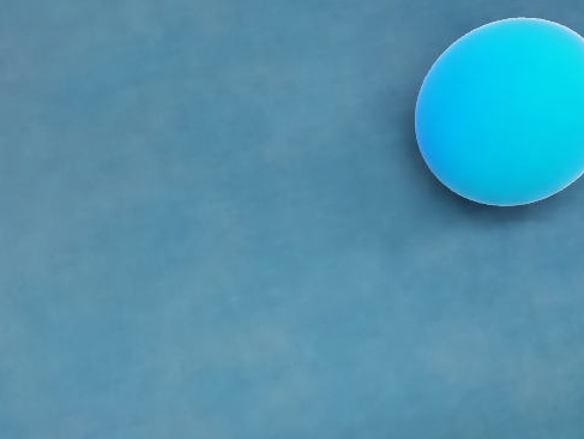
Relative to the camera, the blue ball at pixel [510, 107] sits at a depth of 0.160 metres.
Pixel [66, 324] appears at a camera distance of 0.202 metres.
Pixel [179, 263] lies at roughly 0.207 metres from the camera.
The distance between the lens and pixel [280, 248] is 0.209 metres.
